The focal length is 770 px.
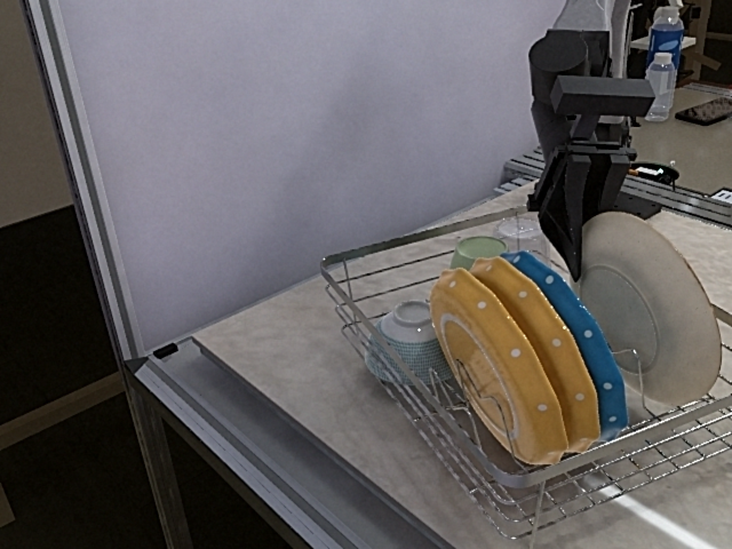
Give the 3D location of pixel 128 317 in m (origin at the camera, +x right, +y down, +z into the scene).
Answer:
(-0.300, 0.054, 0.973)

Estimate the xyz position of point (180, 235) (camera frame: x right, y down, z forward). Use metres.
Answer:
(-0.246, -0.052, 1.016)

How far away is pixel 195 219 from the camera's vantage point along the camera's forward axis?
1.023 meters

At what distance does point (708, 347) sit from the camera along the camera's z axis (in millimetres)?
656

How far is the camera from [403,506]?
2.286ft

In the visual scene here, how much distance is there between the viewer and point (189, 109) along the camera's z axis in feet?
3.160

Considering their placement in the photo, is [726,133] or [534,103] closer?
[534,103]

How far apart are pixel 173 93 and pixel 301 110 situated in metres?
0.198

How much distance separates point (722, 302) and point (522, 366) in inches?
18.78

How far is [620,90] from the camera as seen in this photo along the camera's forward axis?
0.718 m

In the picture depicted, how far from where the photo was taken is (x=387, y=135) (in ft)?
3.931

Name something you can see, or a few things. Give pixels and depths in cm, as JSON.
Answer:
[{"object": "metal wire dish rack", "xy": [682, 420], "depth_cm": 61.0}, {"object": "phone", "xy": [706, 118], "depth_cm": 149.9}, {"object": "orange scalloped plate", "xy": [530, 414], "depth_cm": 61.0}]

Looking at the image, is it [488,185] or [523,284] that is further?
[488,185]

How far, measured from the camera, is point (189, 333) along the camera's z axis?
3.520 ft

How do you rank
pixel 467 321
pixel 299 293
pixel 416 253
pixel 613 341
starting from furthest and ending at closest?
pixel 416 253
pixel 299 293
pixel 613 341
pixel 467 321

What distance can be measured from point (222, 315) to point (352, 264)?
20.2 cm

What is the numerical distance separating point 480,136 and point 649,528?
82.9 cm

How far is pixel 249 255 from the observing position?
43.43 inches
